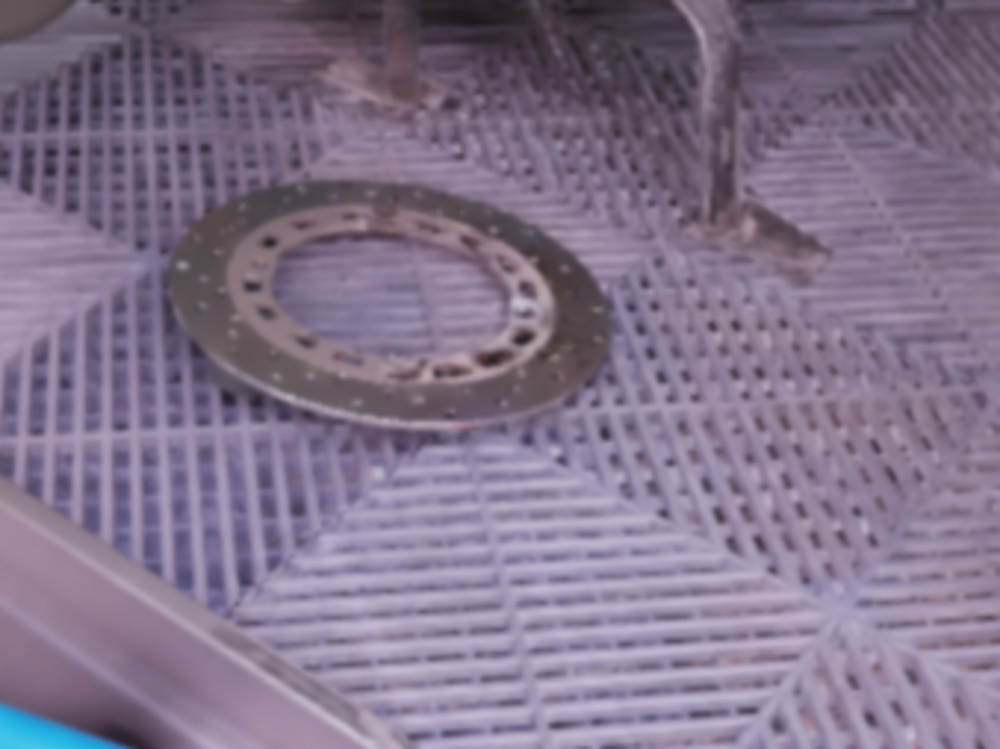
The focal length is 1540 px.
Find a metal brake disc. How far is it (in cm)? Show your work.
Pixel: (228, 334)
Opposite edges: (168, 267), (610, 341)
Size in pixels = √((610 - 168)² + (341 - 267)²) = 448 px
Physical size ≈ 22.7 cm
Depth = focal length · physical size / size in pixels = 1540 · 22.7 / 448 = 78.0 cm
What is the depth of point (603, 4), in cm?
109.6
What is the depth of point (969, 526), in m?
0.703
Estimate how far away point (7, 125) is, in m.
0.939
